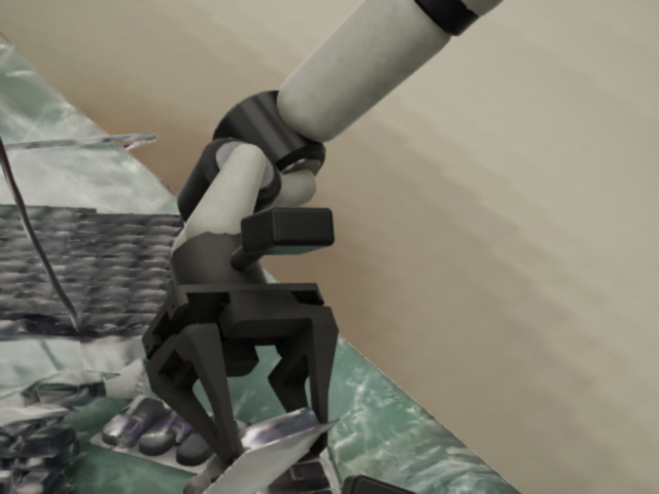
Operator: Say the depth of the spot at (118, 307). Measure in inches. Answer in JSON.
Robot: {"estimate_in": 40.8}
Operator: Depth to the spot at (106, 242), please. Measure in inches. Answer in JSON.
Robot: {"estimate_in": 43.4}
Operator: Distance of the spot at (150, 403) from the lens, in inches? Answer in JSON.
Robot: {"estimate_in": 39.9}
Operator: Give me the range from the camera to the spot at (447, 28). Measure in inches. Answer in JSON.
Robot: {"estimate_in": 36.1}
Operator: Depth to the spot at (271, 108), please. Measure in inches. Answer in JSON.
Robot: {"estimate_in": 37.8}
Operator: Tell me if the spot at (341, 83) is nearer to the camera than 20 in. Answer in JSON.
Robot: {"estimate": false}
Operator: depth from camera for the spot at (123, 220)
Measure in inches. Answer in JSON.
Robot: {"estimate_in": 44.3}
